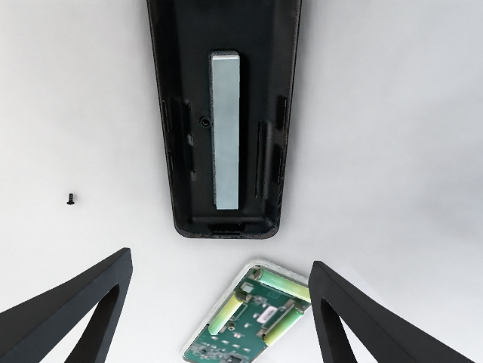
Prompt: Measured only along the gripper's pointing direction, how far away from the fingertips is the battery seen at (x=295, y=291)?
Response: 3.2 centimeters

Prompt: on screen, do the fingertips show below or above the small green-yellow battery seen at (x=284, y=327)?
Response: above

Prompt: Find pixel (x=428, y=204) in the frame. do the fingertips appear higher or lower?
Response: lower

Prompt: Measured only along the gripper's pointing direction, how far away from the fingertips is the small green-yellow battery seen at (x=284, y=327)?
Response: 3.3 centimeters

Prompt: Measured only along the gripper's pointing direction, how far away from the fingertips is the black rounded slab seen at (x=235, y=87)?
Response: 3.6 centimeters

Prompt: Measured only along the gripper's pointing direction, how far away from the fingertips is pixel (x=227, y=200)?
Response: 3.7 centimeters

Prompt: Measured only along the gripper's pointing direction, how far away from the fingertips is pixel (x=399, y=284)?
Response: 4.1 centimeters

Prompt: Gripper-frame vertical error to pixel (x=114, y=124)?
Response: up: 5.1 centimeters

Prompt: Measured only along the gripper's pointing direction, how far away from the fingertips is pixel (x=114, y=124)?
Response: 4.2 centimeters

